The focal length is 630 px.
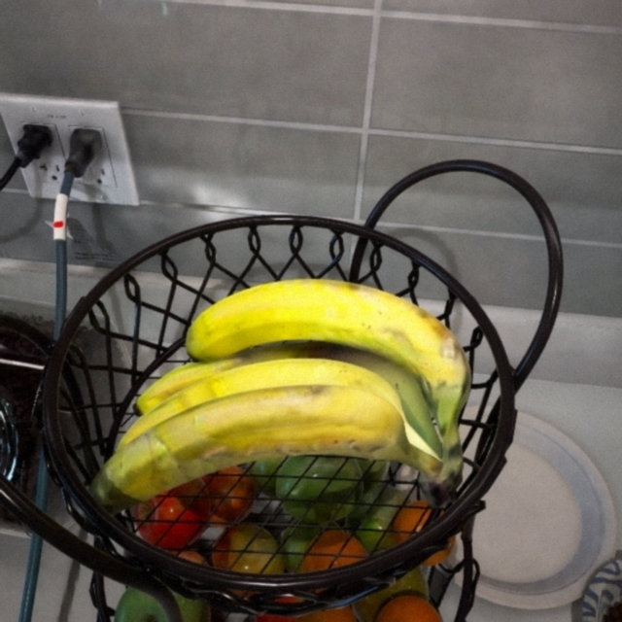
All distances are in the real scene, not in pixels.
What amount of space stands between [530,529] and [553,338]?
21.1 cm

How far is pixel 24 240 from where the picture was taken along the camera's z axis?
0.71 m

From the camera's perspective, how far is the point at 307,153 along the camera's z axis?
59.1cm

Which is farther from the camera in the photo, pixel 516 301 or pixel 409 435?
pixel 516 301

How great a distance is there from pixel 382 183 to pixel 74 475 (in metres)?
0.41

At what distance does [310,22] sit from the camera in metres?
0.50

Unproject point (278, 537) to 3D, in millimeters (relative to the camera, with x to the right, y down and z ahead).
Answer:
(-32, 225, 623)

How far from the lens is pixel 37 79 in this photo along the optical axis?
56.6 centimetres

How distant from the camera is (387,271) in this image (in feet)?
2.26

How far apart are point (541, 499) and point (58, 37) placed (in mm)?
638

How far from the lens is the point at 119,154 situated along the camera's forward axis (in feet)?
1.99

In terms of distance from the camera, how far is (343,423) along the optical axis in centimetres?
31.8

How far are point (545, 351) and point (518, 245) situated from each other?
0.508ft

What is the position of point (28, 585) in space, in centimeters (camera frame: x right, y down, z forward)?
(-20.9, 20.3, 46.5)

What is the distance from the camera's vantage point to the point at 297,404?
1.047 ft

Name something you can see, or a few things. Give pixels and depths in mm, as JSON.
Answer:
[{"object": "blue cable", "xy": [64, 187], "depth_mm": 551}]

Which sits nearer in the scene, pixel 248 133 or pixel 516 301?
pixel 248 133

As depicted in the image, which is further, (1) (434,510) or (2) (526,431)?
(2) (526,431)
